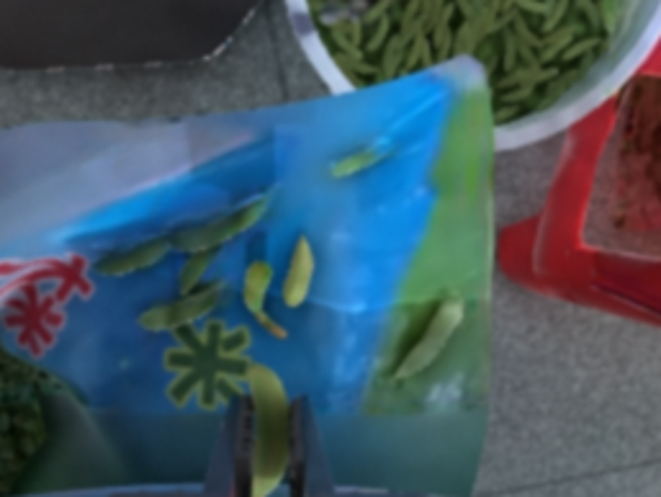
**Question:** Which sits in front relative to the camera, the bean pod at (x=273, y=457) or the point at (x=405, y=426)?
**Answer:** The bean pod at (x=273, y=457).

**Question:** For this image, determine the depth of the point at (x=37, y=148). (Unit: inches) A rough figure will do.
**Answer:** About 11in.

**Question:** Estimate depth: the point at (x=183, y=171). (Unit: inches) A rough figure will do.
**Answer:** About 11in.

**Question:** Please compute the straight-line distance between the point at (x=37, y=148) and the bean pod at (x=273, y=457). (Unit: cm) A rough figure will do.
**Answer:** About 18cm.

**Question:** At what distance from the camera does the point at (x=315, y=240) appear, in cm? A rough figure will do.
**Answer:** About 31cm.

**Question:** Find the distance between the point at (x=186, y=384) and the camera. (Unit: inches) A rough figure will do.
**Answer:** About 13in.

